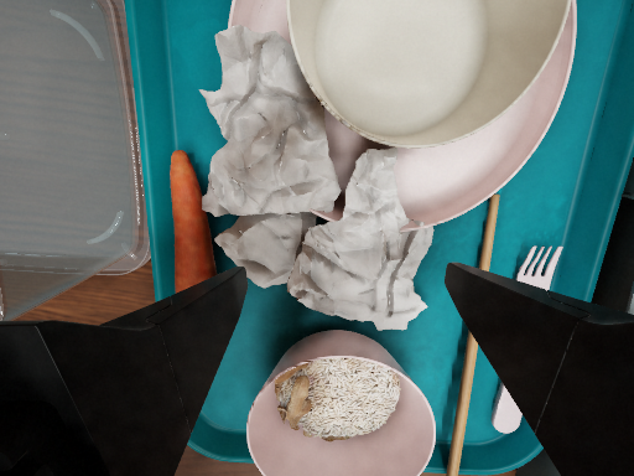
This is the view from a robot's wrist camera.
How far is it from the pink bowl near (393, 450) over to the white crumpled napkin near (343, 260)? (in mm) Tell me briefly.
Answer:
Roughly 149 mm in a straight line.
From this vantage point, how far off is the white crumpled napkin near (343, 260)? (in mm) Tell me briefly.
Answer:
Depth: 160 mm.
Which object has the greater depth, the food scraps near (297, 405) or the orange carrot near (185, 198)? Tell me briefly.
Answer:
The food scraps, I'd say.
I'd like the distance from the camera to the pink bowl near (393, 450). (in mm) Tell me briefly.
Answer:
187 mm, roughly.
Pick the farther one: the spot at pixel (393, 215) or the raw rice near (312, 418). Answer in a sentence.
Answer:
The raw rice near (312, 418) is deeper.
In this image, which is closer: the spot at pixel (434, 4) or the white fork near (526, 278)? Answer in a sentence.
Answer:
The spot at pixel (434, 4) is the nearer one.
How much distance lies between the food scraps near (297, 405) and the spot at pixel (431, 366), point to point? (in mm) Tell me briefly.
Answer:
Estimated: 110 mm.
